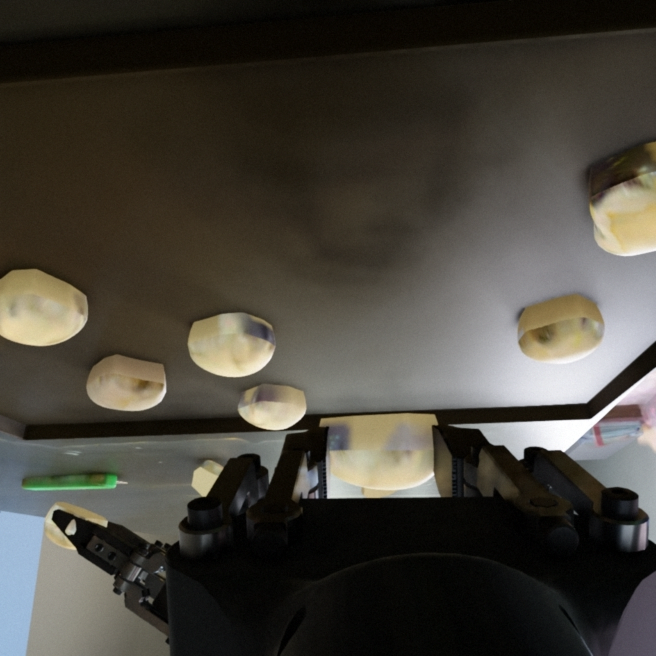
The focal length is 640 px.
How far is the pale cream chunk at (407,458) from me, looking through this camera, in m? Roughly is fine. The depth is 0.20 meters.
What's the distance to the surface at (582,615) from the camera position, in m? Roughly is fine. About 0.10 meters.
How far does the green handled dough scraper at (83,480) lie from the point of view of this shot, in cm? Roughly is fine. It's about 77 centimeters away.
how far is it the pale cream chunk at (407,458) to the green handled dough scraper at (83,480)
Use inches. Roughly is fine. Somewhere around 26 inches.
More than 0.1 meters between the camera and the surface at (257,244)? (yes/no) Yes.
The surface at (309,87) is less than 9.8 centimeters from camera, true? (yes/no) No.
